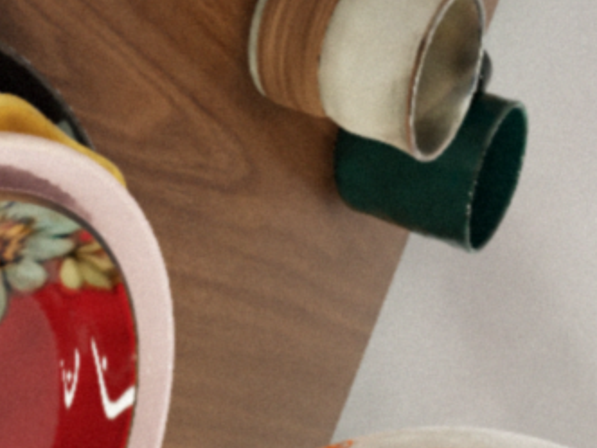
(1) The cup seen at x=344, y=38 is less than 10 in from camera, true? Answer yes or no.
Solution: no
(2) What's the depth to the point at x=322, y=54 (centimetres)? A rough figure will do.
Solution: 44 cm
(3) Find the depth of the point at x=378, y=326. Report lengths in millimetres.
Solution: 794 mm
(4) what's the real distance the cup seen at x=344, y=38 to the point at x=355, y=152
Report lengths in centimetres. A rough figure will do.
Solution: 13 cm
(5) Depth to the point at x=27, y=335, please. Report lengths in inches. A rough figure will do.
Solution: 12 in
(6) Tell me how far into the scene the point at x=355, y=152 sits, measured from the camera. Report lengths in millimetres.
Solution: 557 mm
